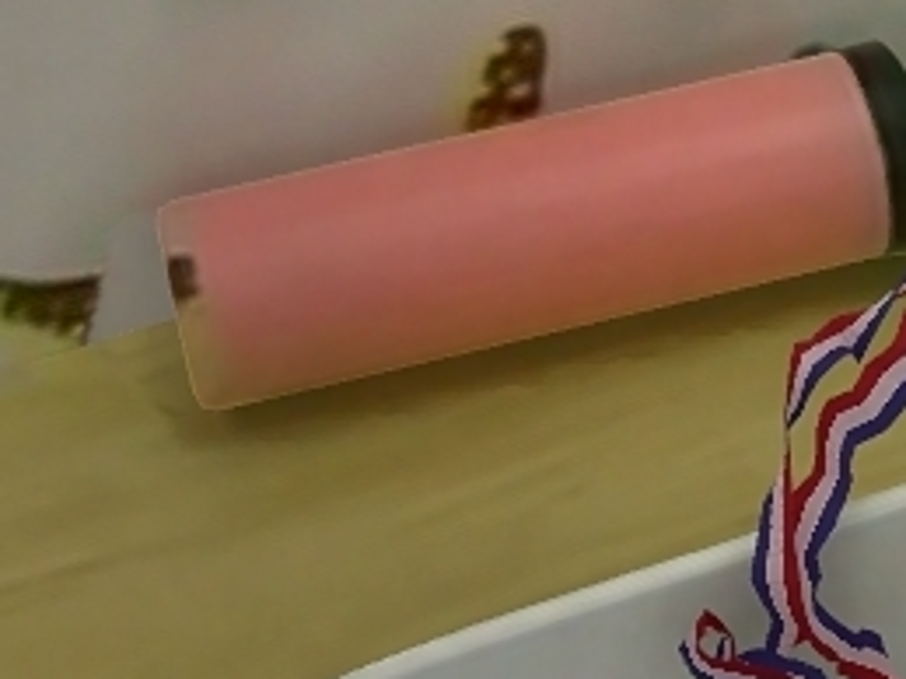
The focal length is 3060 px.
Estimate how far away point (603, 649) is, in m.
0.582
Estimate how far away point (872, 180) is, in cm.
69.6
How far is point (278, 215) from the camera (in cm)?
68.4
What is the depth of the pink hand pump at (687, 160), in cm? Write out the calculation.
Real size ≈ 4.8 cm
Endpoints: (671, 88), (717, 293)
Size in pixels = √((717 - 671)² + (293 - 88)²) = 210 px
Depth = focal length · real size / size in pixels = 3060 · 4.8 / 210 = 69.9 cm
